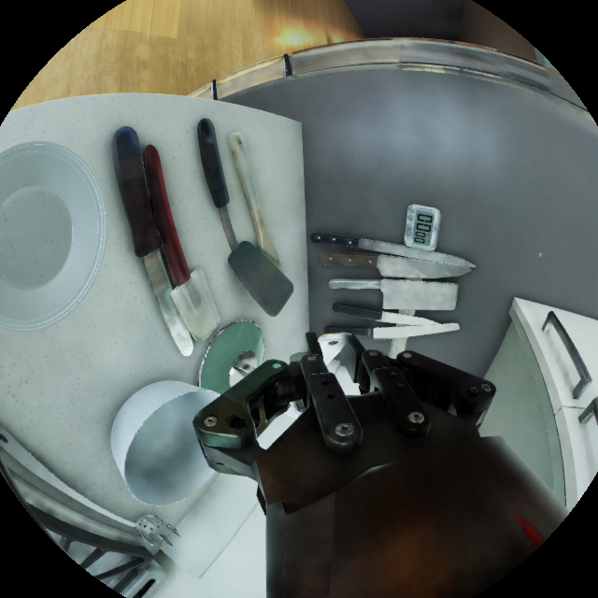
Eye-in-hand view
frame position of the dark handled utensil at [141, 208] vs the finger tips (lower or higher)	Higher.
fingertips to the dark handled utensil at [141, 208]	Left: 17 cm, up: 11 cm, forward: 5 cm.
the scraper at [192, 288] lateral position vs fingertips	Left: 14 cm.
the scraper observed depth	27 cm.
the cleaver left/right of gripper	Right.
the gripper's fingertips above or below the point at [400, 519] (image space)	Above.
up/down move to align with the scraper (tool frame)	Up: 2 cm.
